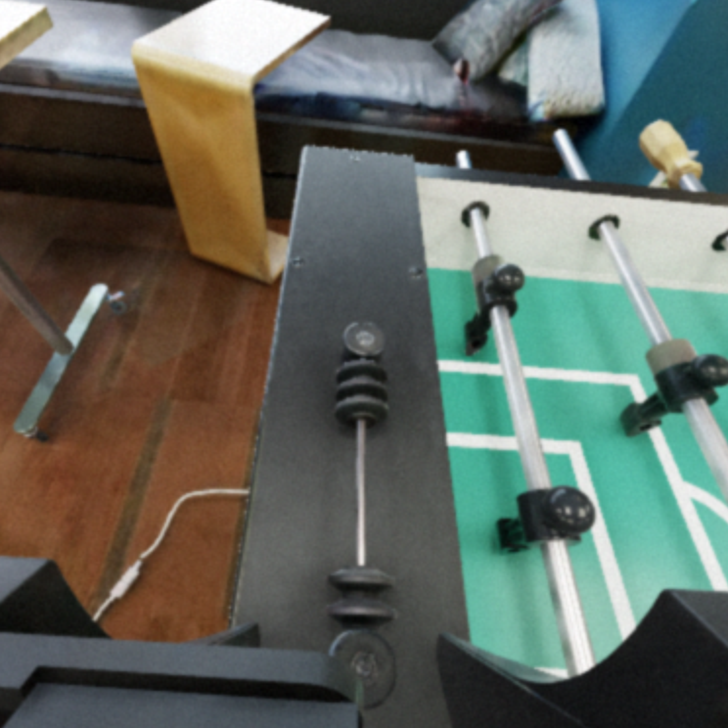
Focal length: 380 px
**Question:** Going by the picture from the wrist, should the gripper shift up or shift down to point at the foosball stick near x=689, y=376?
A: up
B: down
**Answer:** A: up

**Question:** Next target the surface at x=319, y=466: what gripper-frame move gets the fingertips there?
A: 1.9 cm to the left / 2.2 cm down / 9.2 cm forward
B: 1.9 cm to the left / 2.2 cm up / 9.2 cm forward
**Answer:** B: 1.9 cm to the left / 2.2 cm up / 9.2 cm forward

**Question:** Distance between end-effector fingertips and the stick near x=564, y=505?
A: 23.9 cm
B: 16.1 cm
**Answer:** B: 16.1 cm

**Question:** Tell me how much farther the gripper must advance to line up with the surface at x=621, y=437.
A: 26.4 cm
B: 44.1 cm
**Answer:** A: 26.4 cm

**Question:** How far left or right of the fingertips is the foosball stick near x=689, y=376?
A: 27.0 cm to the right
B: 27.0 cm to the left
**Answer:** A: 27.0 cm to the right

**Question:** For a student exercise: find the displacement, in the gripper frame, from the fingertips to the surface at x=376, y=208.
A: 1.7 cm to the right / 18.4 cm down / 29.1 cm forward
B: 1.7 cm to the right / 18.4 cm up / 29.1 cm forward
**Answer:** B: 1.7 cm to the right / 18.4 cm up / 29.1 cm forward

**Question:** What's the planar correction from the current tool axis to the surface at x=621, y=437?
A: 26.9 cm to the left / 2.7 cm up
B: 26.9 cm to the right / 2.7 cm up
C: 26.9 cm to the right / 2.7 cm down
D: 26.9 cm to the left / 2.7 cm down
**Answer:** C: 26.9 cm to the right / 2.7 cm down

